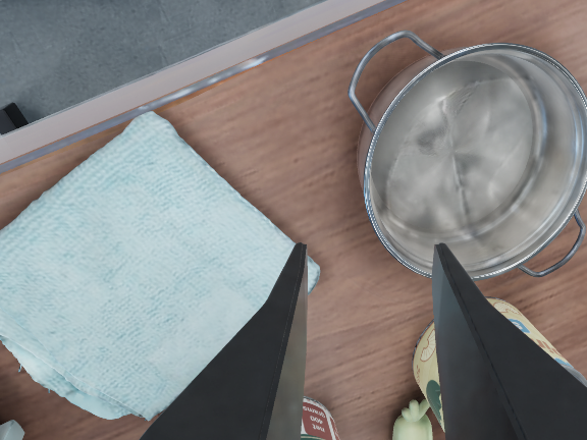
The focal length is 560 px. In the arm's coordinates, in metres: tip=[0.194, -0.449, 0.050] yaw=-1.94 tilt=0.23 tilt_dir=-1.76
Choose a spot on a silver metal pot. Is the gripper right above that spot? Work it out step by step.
Silver metal pot: pixel (522, 115)
Going straight down, the gripper lands at: (305, 155)
Error right in the image ≈ 0.098 m
Error up in the image ≈ 0.012 m
Image right, in the arm's axes = (cos(yaw), sin(yaw)) = (cos(-1.94), sin(-1.94)) = (-0.361, -0.933)
Image up, in the arm's axes = (-sin(yaw), cos(yaw)) = (0.933, -0.361)
Move = error right × image right + error up × image up = 0.098 × (-0.361, -0.933) + 0.012 × (0.933, -0.361) = (-0.024, -0.096) m
Target = tip + move = (0.194, -0.449) + (-0.024, -0.096) = (0.170, -0.545) m
Distance to move = √((-0.024)² + (-0.096)²) = 0.099 m
Lined up (within 0.02 m)? 0.099 ≥ 0.02, so no
